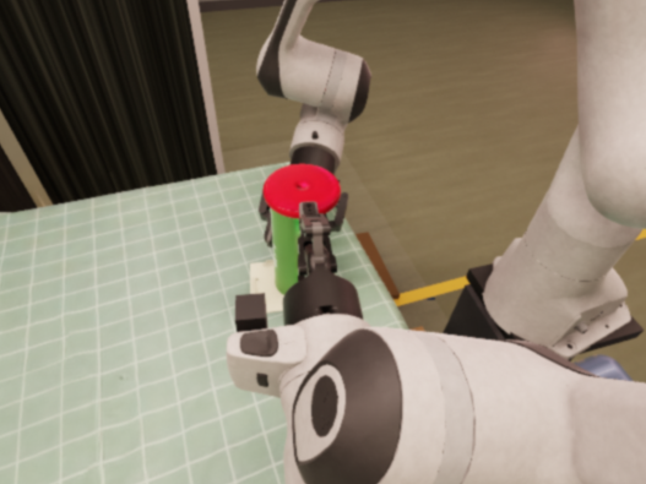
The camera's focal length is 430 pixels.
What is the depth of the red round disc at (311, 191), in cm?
53.1
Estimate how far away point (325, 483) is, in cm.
24.2
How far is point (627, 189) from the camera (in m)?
0.372
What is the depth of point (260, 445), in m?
0.536
